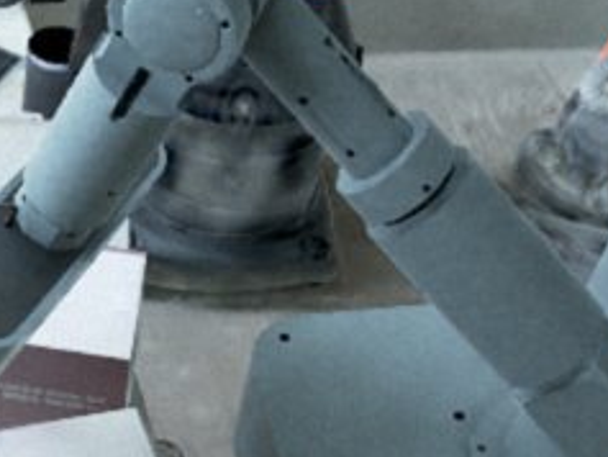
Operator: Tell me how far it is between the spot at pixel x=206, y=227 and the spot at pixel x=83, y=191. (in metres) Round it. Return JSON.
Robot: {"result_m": 1.4}
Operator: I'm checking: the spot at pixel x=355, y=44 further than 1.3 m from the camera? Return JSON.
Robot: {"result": true}
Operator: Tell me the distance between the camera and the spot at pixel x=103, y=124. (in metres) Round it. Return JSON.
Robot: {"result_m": 0.5}
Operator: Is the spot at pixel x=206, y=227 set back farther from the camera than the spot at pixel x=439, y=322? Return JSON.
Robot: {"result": true}
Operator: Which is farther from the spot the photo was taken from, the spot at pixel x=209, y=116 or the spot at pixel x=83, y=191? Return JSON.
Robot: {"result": "spot at pixel x=209, y=116"}
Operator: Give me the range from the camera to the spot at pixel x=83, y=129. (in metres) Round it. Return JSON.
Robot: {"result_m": 0.5}
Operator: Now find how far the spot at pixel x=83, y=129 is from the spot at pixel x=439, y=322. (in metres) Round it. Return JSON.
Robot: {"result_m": 1.1}
